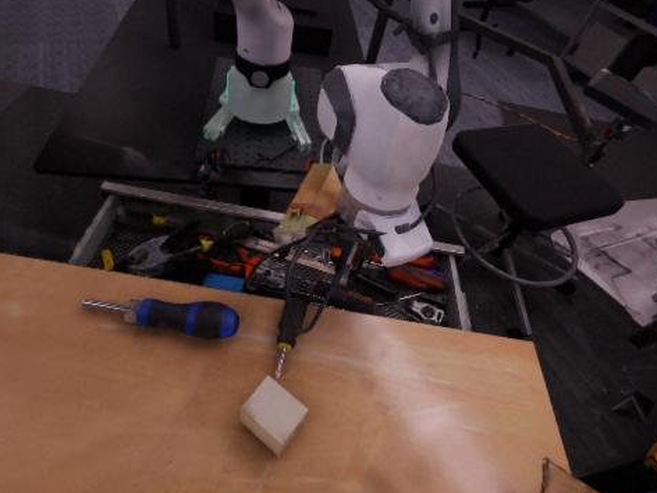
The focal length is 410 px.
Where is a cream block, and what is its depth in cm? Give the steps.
Position in the image: (269, 422)
Opposite edges: (250, 396), (294, 433)
Apparent span = √((294 − 250)² + (433 − 396)²) = 57 px
True span ≈ 5.5 cm
Distance = focal length × true span ÷ apparent span = 410 × 5.5 ÷ 57 = 39.6 cm
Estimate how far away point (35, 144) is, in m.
1.864
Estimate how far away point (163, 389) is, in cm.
43.8
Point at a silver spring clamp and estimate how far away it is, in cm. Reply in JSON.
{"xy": [155, 254], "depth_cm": 64.1}
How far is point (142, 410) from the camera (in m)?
0.421
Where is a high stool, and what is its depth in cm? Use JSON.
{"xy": [522, 153], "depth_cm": 146.4}
